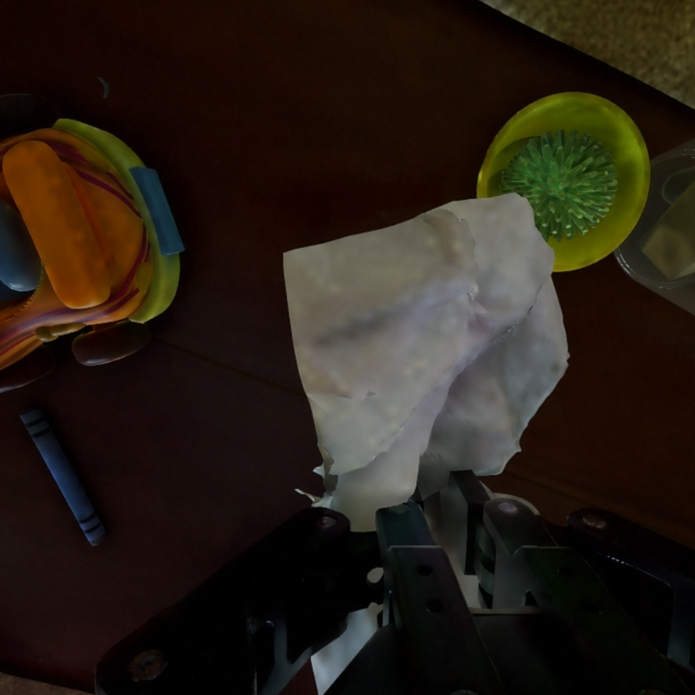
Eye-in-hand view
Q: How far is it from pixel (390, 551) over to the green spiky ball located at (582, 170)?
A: 13.9cm
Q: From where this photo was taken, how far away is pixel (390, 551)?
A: 9.4cm
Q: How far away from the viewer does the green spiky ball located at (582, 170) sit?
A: 16.1cm
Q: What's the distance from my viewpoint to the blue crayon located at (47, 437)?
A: 21.7cm
